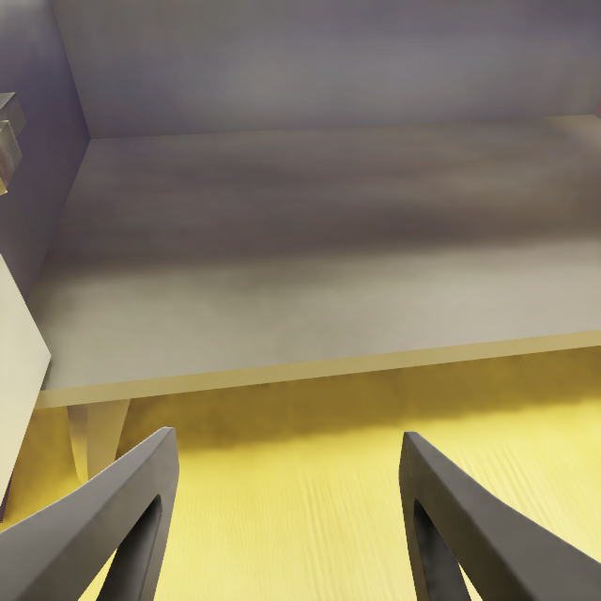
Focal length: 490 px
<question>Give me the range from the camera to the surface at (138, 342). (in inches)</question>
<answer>Approximately 10.4 inches</answer>
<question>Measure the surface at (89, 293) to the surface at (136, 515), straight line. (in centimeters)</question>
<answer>Approximately 23.3 centimeters</answer>
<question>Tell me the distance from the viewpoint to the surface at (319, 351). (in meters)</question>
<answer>Approximately 0.262 meters</answer>
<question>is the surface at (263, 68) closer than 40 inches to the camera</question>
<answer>Yes</answer>
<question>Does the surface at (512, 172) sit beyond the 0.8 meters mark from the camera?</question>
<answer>No</answer>
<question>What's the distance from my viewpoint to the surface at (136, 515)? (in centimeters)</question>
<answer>Approximately 8.7 centimeters</answer>
